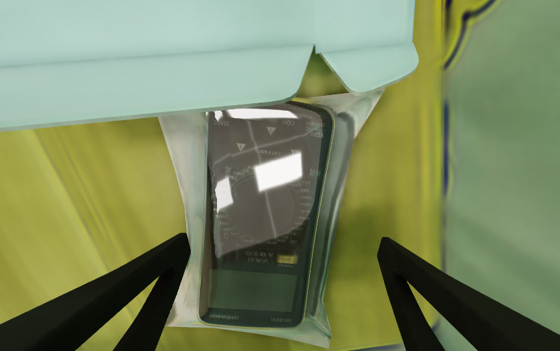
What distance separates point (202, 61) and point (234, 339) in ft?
0.783

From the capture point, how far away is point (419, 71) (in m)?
0.124

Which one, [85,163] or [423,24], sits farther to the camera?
[85,163]

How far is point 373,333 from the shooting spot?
7.90 inches

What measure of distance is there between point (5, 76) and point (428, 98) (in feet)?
0.704

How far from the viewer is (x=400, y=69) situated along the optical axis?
76 millimetres

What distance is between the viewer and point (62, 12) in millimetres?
85

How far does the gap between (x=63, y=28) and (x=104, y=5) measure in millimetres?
20

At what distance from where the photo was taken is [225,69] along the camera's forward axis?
80mm

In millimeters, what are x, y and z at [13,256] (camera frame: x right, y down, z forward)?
(-220, 64, 186)

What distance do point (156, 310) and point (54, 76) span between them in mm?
101

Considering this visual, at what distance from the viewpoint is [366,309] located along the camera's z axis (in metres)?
0.191

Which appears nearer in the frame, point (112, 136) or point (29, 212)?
point (112, 136)

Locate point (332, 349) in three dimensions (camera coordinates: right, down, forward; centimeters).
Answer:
(5.4, 16.9, 20.9)

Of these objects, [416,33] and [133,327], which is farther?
[416,33]

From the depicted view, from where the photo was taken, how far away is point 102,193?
0.535ft

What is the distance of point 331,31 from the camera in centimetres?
9.1

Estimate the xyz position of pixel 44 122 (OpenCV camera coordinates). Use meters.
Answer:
(-0.070, -0.017, 0.064)

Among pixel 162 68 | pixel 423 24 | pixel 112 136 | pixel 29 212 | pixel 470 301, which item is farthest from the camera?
pixel 29 212

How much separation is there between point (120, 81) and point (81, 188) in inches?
5.15

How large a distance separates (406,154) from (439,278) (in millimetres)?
98

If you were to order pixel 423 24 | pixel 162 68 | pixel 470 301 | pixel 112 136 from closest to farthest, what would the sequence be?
1. pixel 470 301
2. pixel 162 68
3. pixel 423 24
4. pixel 112 136

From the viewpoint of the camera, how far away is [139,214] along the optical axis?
0.550ft
